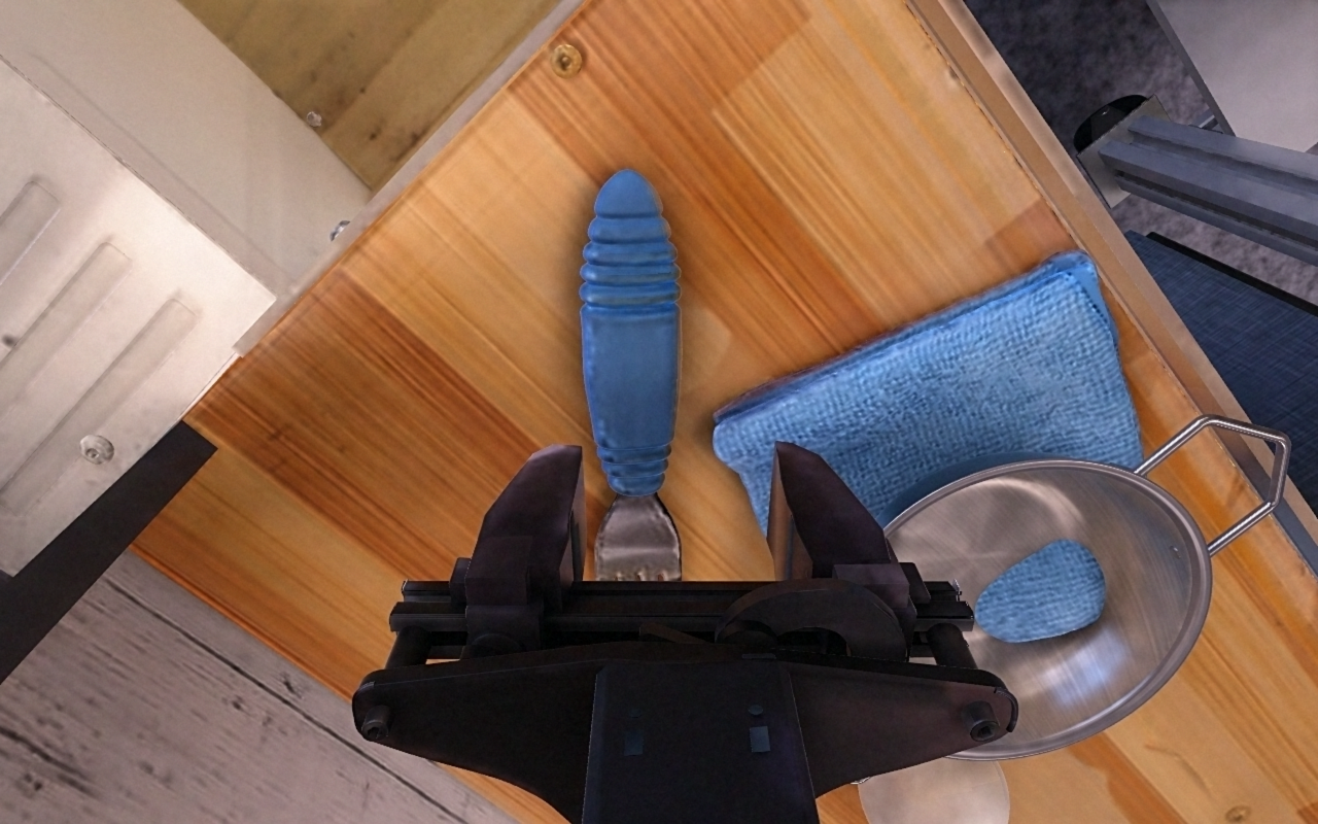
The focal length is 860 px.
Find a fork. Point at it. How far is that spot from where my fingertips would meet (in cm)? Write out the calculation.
Where the fingertips would meet: pixel (677, 487), depth ~ 19.0 cm
Fork: pixel (614, 379), depth ~ 21.2 cm
Ahead = object depth - fingertip depth = 21.2 - 19.0 = 2.2 cm
Right of the fingertips ~ -1.5 cm
Down from the fingertips ~ -2.5 cm
Straight-line distance = sqrt(ahead**2 + right**2 + down**2) = sqrt(2.2**2 + (-1.5)**2 + (-2.5)**2) = 3.7 cm
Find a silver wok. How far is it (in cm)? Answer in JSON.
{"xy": [1147, 584], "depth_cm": 23.7}
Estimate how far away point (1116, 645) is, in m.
0.24
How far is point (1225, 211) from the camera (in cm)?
53.8
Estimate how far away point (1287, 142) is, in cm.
53.7
